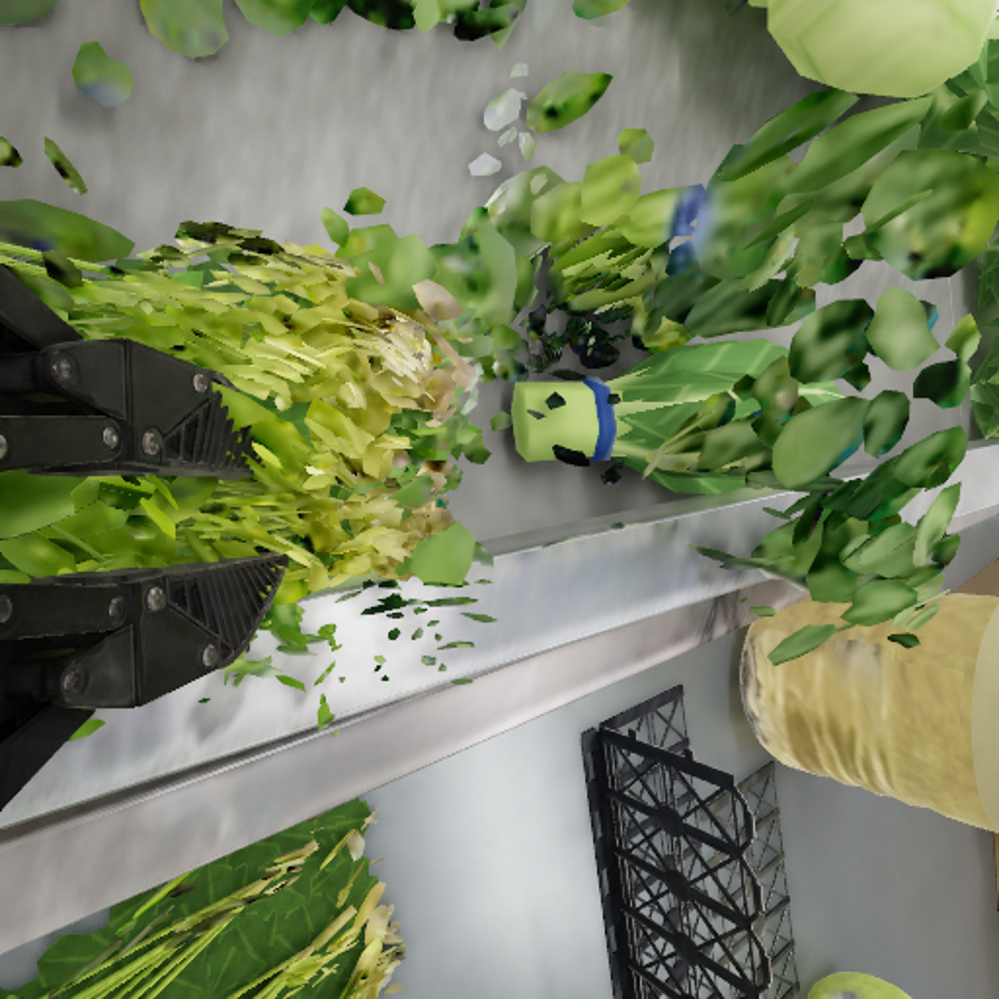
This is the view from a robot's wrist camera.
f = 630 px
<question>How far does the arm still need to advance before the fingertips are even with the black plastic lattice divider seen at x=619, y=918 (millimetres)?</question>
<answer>288 mm</answer>
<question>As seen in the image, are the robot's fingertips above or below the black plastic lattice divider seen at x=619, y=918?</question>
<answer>above</answer>
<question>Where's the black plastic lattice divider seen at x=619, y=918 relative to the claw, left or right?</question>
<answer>right</answer>
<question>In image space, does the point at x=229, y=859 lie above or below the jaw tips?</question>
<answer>below</answer>
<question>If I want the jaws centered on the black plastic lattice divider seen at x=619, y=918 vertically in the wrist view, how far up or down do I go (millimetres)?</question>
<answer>down by 299 mm</answer>
